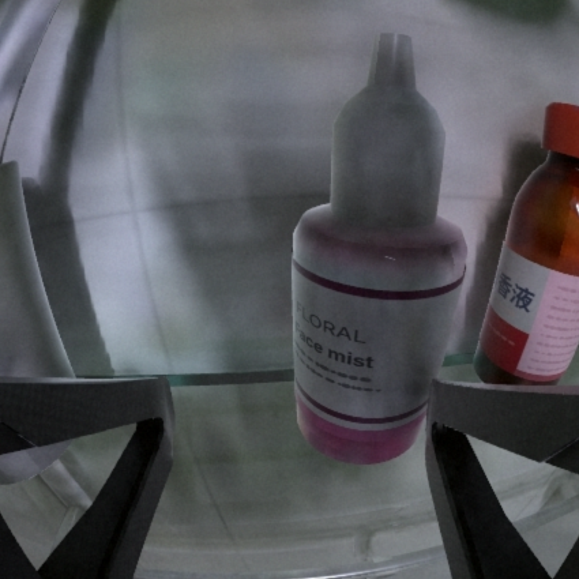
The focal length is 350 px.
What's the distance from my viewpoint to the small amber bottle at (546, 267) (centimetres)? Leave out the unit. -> 8.7
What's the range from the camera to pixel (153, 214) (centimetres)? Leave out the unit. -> 11.7
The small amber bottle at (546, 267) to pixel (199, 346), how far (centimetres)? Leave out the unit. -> 13.1
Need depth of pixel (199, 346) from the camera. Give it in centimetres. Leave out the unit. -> 14.3
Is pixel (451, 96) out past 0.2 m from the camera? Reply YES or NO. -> NO
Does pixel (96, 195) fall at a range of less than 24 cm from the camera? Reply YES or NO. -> YES
